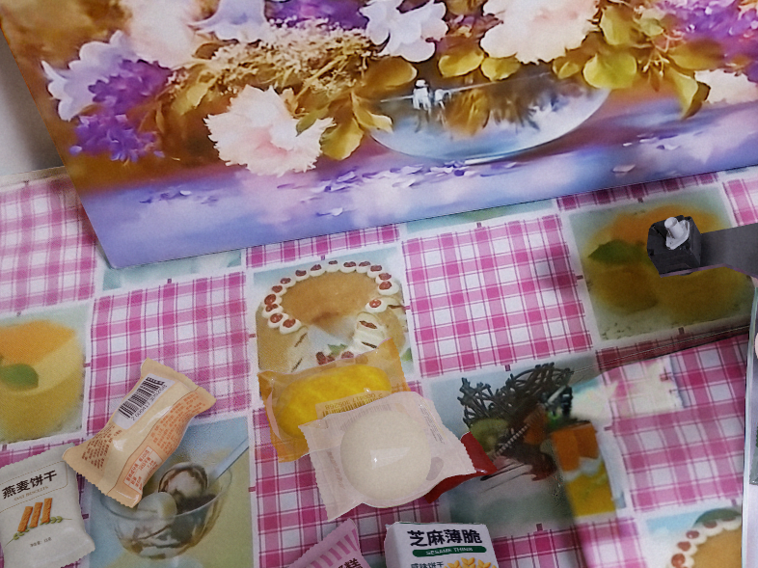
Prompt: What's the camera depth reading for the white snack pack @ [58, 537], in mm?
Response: 671 millimeters

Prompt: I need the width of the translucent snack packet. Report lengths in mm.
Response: 68 millimeters

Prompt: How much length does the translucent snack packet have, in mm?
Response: 97 millimeters

